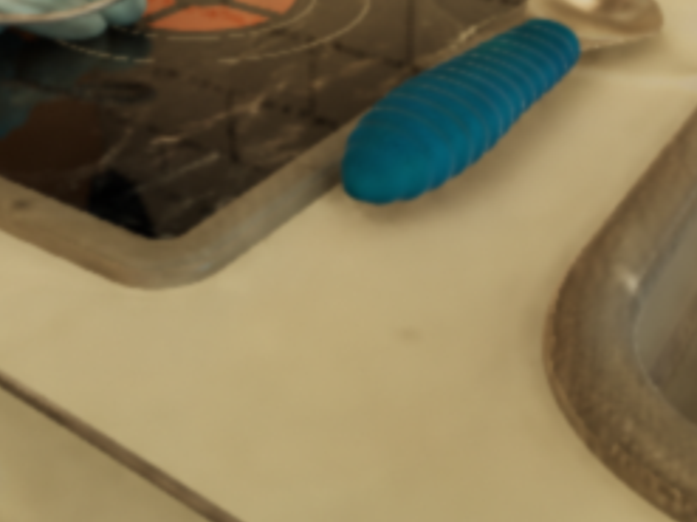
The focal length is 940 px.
Q: Compare the depth of point column 354, row 272 and point column 198, row 435; which is closer to the camera?
A: Point column 198, row 435 is closer to the camera.
Q: What is the depth value of point column 562, row 399? I need it in centimeters.
A: That's 13.4 cm.
Q: For point column 317, row 66 and point column 26, row 314, how much farther from the camera is the first? I need it in centimeters.
A: Around 7.0 cm deeper.
Q: From the camera, how far is the spoon @ column 404, row 167? I need it in centimeters.
A: It's about 17.0 cm away.
Q: Tell me whether point column 421, row 196 is closer to the camera than point column 229, row 289. True or false?
A: false
Q: Work out how far point column 354, row 272 is from the spoon @ column 404, row 167. I need it in centimeters.
A: Roughly 2.3 cm in a straight line.
Q: Not the pixel distance, the real one: how far is point column 421, row 196 from point column 26, row 314? I need it in centimeters.
A: Approximately 7.5 cm.
